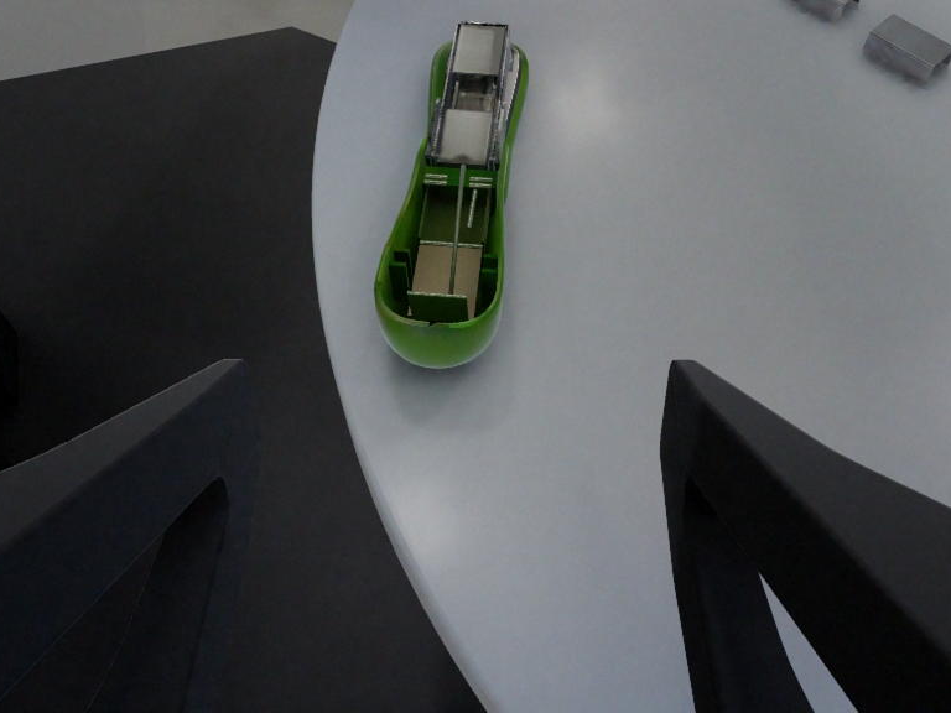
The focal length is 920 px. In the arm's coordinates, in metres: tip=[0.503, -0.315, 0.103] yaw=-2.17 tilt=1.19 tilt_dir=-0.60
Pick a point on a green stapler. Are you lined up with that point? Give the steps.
Green stapler: at (462, 286)
Where the gripper would land if lowered straight down: (472, 603)
Offset right in the image ~ -0.003 m
Offset up in the image ~ 0.065 m
Image right, in the arm's axes = (cos(yaw), sin(yaw)) = (cos(-2.17), sin(-2.17)) = (-0.564, -0.826)
Image up, in the arm's axes = (-sin(yaw), cos(yaw)) = (0.826, -0.564)
Move = offset right * image right + offset up * image up = -0.003 * (-0.564, -0.826) + 0.065 * (0.826, -0.564) = (0.055, -0.034) m
Goal = tip + move = (0.503, -0.315) + (0.055, -0.034) = (0.558, -0.349) m
Distance to move = sqrt(0.055**2 + (-0.034)**2) = 0.065 m
Lined up (within 0.02 m)? 0.065 >= 0.02, so no
